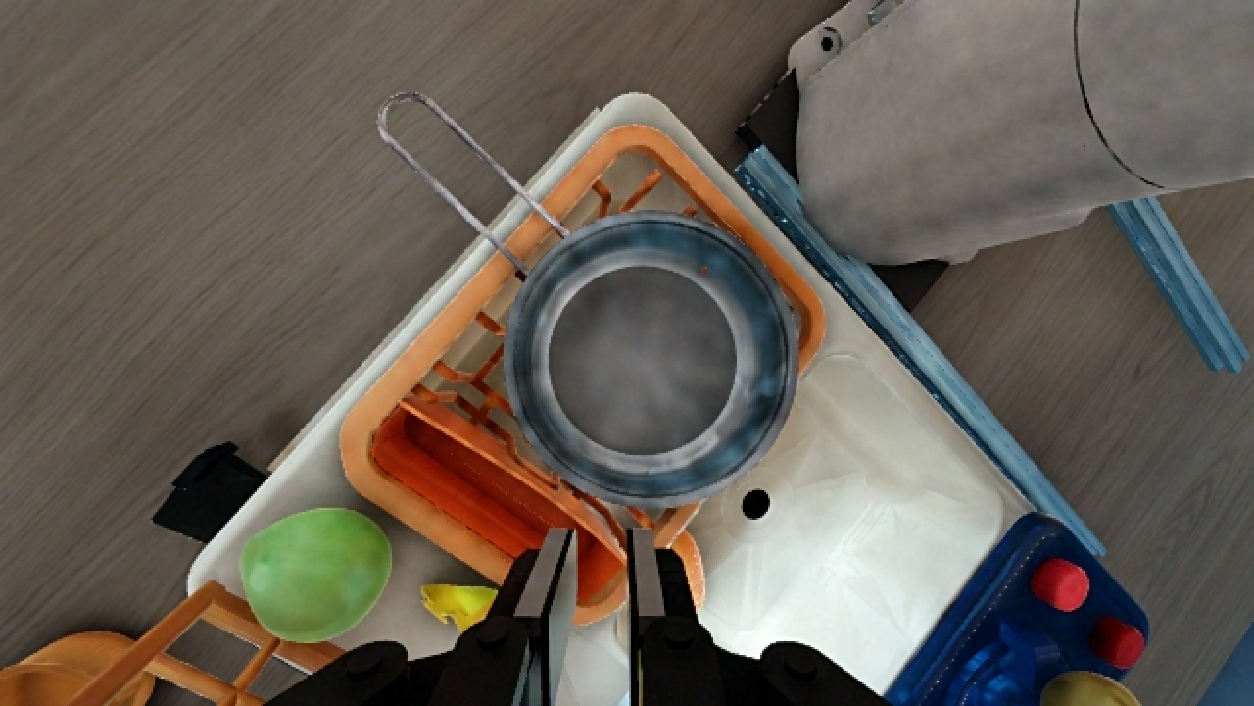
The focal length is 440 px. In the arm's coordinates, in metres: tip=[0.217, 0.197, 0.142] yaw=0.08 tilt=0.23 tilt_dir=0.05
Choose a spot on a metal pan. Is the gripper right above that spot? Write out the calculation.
Metal pan: pixel (680, 422)
Going straight down, the gripper lands at: (561, 441)
Gap right in the picture ≈ 0.042 m
Gap up in the picture ≈ 0.023 m
Picture right, in the arm's axes = (cos(yaw), sin(yaw)) = (cos(0.08), sin(0.08)) = (0.997, 0.080)
Picture up, in the arm's axes = (-sin(yaw), cos(yaw)) = (-0.080, 0.997)
Move = gap right * picture right + gap up * picture up = 0.042 * (0.997, 0.080) + 0.023 * (-0.080, 0.997) = (0.040, 0.026) m
Target = tip + move = (0.217, 0.197) + (0.040, 0.026) = (0.257, 0.223) m
Distance to move = sqrt(0.040^2 + 0.026^2) = 0.048 m
Lined up (within 0.02 m)? 0.048 >= 0.02, so no
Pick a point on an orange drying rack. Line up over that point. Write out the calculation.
Orange drying rack: pixel (386, 434)
Going straight down, the gripper lands at: (561, 441)
Gap right in the picture ≈ -0.065 m
Gap up in the picture ≈ 0.023 m
Picture right, in the arm's axes = (cos(yaw), sin(yaw)) = (cos(0.08), sin(0.08)) = (0.997, 0.080)
Picture up, in the arm's axes = (-sin(yaw), cos(yaw)) = (-0.080, 0.997)
Move = gap right * picture right + gap up * picture up = -0.065 * (0.997, 0.080) + 0.023 * (-0.080, 0.997) = (-0.067, 0.018) m
Target = tip + move = (0.217, 0.197) + (-0.067, 0.018) = (0.150, 0.215) m
Distance to move = sqrt((-0.067)^2 + 0.018^2) = 0.069 m
Already lined up (within 0.02 m)? 0.069 >= 0.02, so no
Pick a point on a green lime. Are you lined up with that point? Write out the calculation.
Green lime: pixel (304, 565)
Going straight down, the gripper lands at: (561, 441)
Gap right in the picture ≈ -0.076 m
Gap up in the picture ≈ -0.001 m
Picture right, in the arm's axes = (cos(yaw), sin(yaw)) = (cos(0.08), sin(0.08)) = (0.997, 0.080)
Picture up, in the arm's axes = (-sin(yaw), cos(yaw)) = (-0.080, 0.997)
Move = gap right * picture right + gap up * picture up = -0.076 * (0.997, 0.080) + (-0.001) * (-0.080, 0.997) = (-0.076, -0.007) m
Target = tip + move = (0.217, 0.197) + (-0.076, -0.007) = (0.141, 0.190) m
Distance to move = sqrt((-0.076)^2 + (-0.007)^2) = 0.076 m
Lined up (within 0.02 m)? 0.076 >= 0.02, so no
